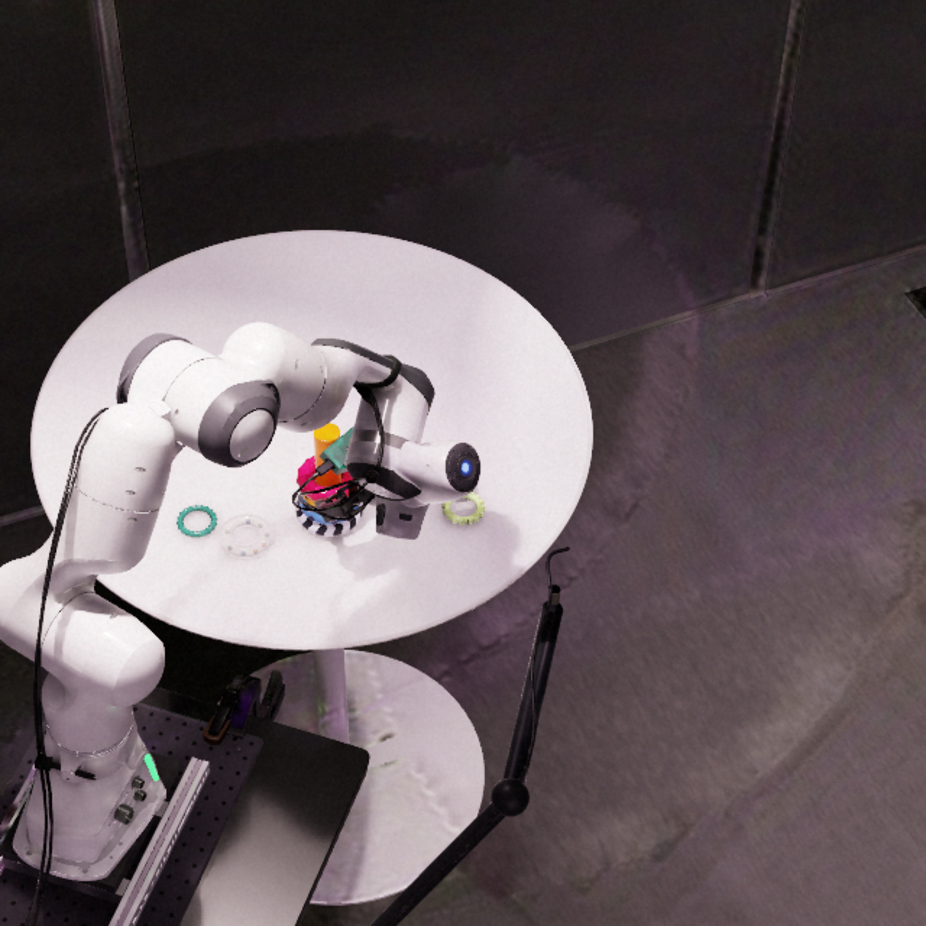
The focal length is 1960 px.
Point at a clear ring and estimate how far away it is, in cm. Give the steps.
Location: (224, 540)
Edges: (218, 535), (273, 535)
Span in pixels = 273 - 218 = 55 px
Physical span ≈ 8.3 cm
Depth = focal length × physical span / span in pixels = 1960 × 8.3 / 55 = 295.8 cm
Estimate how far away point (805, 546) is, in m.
4.420
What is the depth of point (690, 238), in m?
4.677
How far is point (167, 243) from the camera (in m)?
4.019
